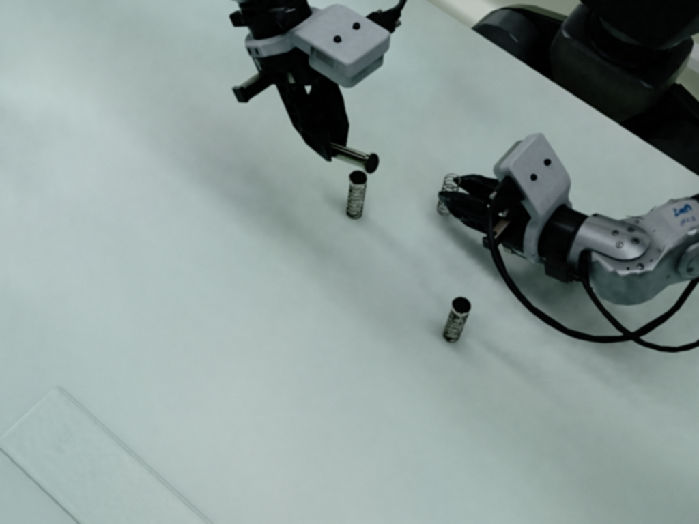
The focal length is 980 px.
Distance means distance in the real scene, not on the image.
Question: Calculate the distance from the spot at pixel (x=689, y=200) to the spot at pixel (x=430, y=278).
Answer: 0.236 m

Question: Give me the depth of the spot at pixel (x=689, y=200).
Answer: 0.796 m

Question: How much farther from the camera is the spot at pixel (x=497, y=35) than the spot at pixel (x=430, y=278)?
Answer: 0.206 m

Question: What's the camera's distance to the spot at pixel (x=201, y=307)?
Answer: 0.870 m

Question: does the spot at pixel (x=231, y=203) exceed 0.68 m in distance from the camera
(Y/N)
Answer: Y

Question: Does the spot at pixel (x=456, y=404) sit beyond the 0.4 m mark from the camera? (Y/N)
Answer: Y

